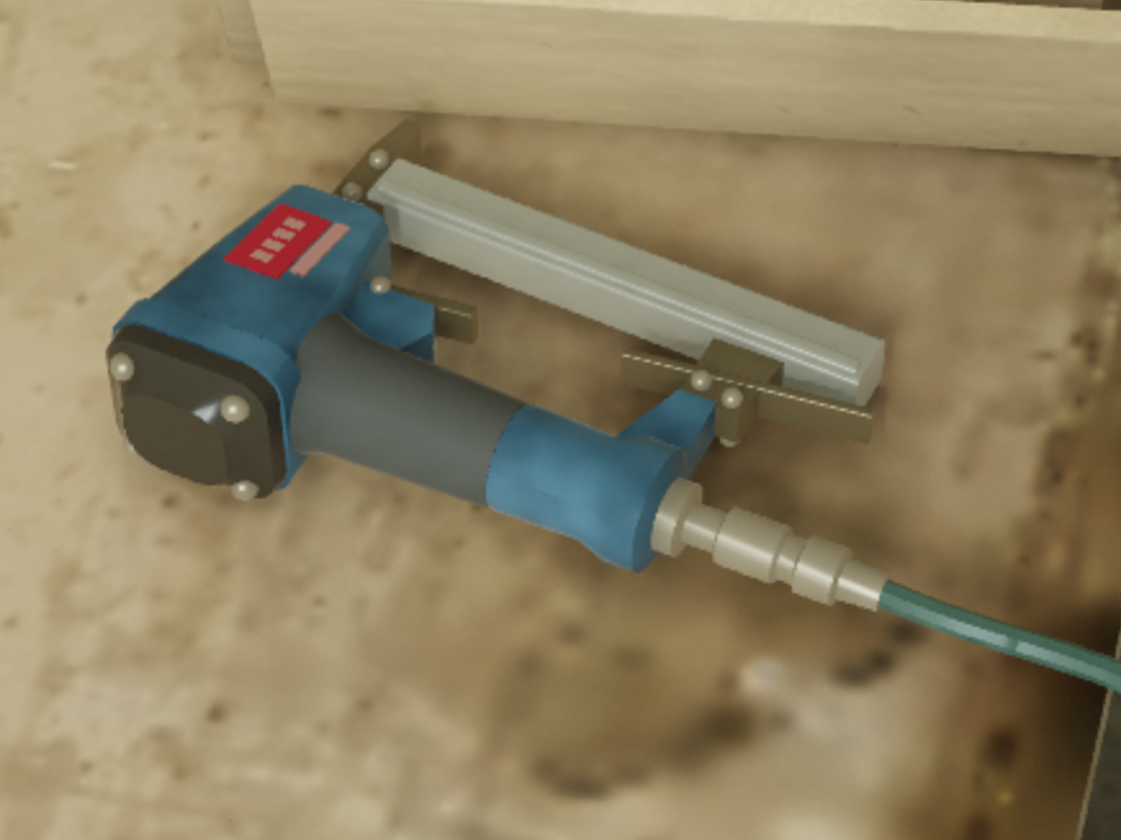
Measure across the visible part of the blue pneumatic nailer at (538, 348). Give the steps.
True size: about 21.3 cm
Opposite edges: (170, 280), (873, 410)
Size in the image = sqrt((873 - 170)^2 + (410 - 280)^2) = 715 px
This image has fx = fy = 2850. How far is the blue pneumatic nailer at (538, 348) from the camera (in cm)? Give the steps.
Depth = focal length * true size / size in the image = 2850 * 21.3 / 715 = 84.9 cm
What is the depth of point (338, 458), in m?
0.846
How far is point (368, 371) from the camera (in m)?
0.837
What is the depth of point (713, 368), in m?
0.863
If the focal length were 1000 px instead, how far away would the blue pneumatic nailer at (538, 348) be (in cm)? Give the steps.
Depth = focal length * true size / size in the image = 1000 * 21.3 / 715 = 29.8 cm
